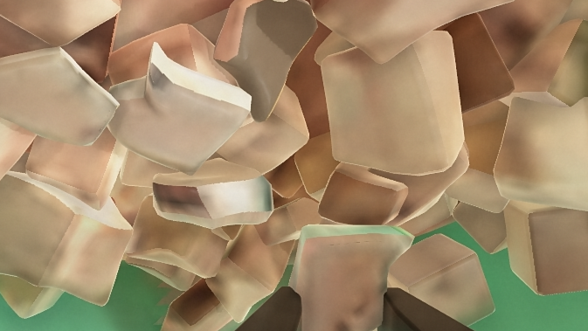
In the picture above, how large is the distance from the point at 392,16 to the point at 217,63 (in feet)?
0.11

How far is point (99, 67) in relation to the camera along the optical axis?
105 millimetres

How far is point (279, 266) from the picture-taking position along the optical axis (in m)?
0.16

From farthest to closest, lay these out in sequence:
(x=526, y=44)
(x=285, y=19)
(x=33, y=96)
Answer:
(x=526, y=44)
(x=285, y=19)
(x=33, y=96)

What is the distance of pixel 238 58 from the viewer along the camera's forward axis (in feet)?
0.32

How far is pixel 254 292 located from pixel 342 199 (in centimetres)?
5.6

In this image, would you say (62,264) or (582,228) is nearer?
(62,264)

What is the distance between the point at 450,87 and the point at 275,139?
0.04m

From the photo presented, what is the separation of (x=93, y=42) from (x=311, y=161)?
6.5cm

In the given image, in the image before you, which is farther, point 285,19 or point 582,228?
point 582,228

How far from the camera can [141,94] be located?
91 millimetres

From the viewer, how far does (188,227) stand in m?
0.14

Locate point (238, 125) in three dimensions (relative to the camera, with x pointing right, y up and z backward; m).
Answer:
(-0.010, 0.007, -0.096)

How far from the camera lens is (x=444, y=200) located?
157mm

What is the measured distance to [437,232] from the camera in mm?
208

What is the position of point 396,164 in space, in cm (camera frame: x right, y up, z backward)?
(1.9, 0.0, -9.8)

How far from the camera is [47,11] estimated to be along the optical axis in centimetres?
7.9

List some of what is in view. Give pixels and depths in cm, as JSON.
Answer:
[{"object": "beige pointed fragment", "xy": [197, 113], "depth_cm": 9.1}, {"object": "pinkish beige chunk", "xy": [356, 274], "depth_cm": 9.9}, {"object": "pale chunk", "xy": [176, 193], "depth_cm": 10.7}]
